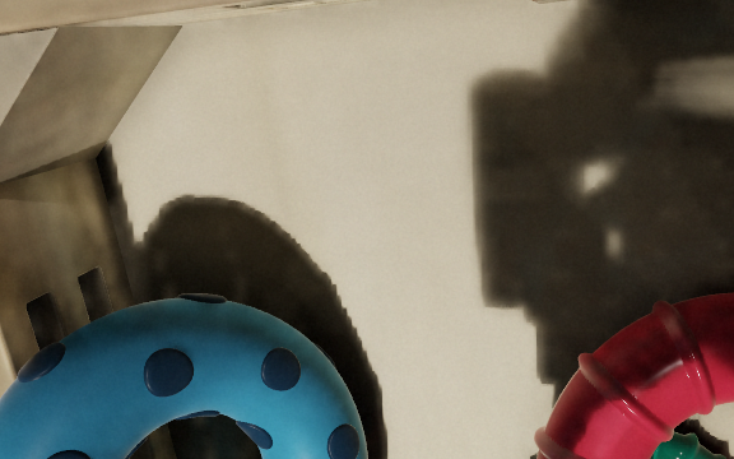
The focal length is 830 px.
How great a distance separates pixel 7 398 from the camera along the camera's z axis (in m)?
0.168

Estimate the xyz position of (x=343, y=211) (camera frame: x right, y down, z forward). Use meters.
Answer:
(-0.005, -0.004, 0.211)

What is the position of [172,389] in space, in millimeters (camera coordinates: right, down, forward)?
(-39, 33, 174)

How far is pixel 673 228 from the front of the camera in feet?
0.631

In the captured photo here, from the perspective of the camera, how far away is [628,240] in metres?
0.196

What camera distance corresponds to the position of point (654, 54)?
0.185m

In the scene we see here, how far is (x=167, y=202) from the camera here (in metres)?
0.222

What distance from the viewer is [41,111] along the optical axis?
180 mm

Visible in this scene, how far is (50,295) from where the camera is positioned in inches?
7.85

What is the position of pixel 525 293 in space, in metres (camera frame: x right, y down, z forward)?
(0.040, 0.016, 0.205)

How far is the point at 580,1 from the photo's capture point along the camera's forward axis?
18.7cm

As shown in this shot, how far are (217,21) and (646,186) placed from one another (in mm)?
108

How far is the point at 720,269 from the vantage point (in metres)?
0.192
